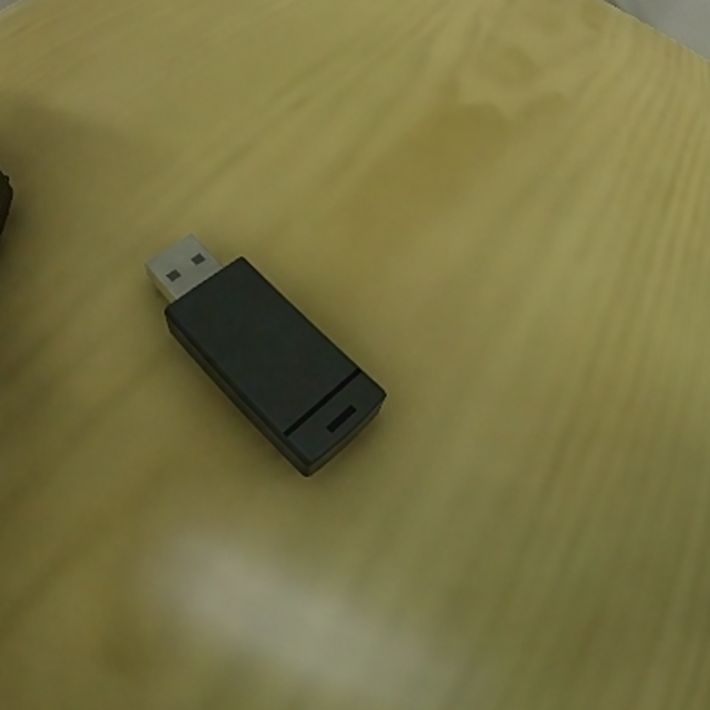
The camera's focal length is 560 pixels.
| distance the point at (707,270) to the point at (31,569) (cm) | 17.5 |
| distance from camera to the point at (707,270) (cm) | 13.5 |
| farther one between the black usb drive at (226,342) and the point at (671,257) | point at (671,257) |
| viewer distance to the point at (31,569) (cm) | 8.0 |
| Distance (the black usb drive at (226,342), the point at (524,624)) (cm) | 7.2 |
